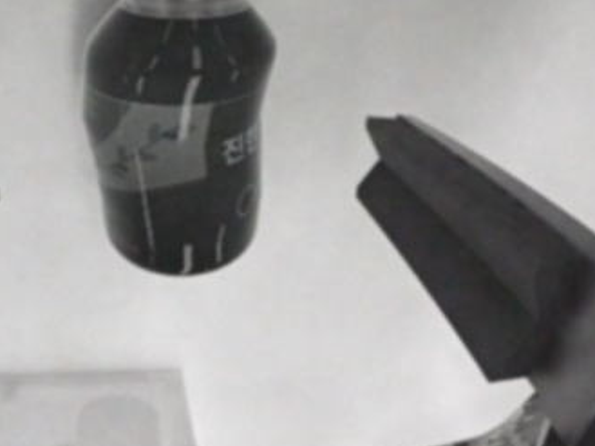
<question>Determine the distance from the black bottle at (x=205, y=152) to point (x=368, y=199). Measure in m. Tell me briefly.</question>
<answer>Straight-line distance, the black bottle at (x=205, y=152) to point (x=368, y=199): 0.06 m.</answer>
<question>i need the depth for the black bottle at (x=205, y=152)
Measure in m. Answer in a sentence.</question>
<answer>The photo places the black bottle at (x=205, y=152) at a depth of 0.15 m.</answer>
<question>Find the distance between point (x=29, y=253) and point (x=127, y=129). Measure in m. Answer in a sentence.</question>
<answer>The real-world distance between point (x=29, y=253) and point (x=127, y=129) is approximately 0.14 m.</answer>
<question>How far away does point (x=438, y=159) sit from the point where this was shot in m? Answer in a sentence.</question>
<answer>Point (x=438, y=159) lies at roughly 0.08 m from the camera.</answer>
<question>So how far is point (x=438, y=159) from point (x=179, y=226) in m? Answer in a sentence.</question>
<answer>The Euclidean distance from point (x=438, y=159) to point (x=179, y=226) measures 0.11 m.</answer>
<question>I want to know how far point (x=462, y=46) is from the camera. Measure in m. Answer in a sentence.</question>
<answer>The photo places point (x=462, y=46) at a depth of 0.23 m.</answer>
